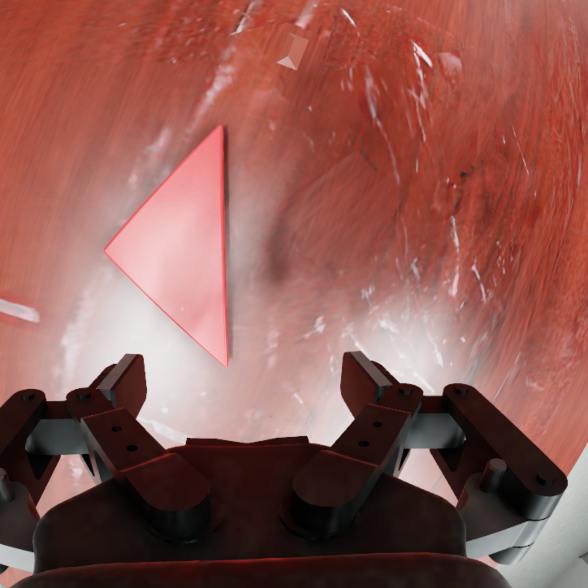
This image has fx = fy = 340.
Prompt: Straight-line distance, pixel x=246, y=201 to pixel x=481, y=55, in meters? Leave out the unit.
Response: 0.206

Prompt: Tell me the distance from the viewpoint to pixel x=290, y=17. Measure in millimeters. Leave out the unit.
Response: 160

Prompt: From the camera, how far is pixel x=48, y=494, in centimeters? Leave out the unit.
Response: 20.0

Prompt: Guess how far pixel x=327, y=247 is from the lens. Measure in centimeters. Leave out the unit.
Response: 19.0

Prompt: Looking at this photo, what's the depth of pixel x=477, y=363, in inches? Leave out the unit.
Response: 8.8

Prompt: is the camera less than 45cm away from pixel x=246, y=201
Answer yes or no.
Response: yes

